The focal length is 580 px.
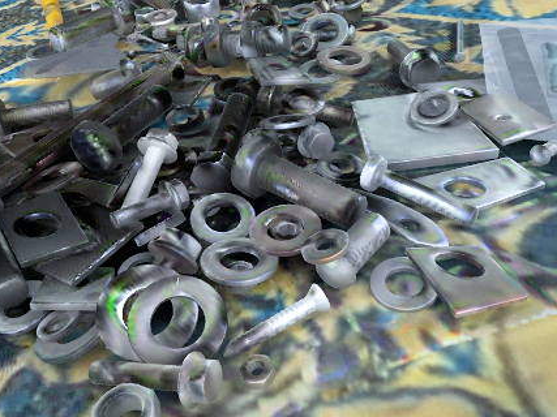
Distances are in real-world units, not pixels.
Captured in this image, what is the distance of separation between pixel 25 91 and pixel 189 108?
0.292 ft

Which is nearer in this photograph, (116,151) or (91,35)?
(116,151)

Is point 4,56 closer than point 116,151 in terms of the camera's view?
No

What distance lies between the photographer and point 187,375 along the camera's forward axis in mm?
133

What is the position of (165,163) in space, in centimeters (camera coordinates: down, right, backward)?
(-1.7, -4.2, -21.5)

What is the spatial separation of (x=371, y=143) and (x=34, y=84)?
0.168 m

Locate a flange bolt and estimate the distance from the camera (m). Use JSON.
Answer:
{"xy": [206, 377], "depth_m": 0.132}

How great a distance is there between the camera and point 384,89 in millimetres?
234

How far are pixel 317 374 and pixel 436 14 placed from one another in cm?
20.1

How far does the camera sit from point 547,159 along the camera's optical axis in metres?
0.184

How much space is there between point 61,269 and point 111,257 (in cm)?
1.7

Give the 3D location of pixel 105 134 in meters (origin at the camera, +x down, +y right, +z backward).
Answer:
(-0.026, -0.061, -0.205)

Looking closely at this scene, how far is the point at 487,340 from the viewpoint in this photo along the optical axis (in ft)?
0.471

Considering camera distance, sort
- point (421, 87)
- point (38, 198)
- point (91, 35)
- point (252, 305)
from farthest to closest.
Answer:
point (91, 35), point (421, 87), point (38, 198), point (252, 305)

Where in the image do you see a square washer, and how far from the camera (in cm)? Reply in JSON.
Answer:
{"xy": [59, 210], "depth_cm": 18.9}

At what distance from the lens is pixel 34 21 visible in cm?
33.0

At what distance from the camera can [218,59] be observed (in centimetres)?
25.0

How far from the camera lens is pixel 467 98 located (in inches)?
8.34

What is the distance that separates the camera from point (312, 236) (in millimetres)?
160
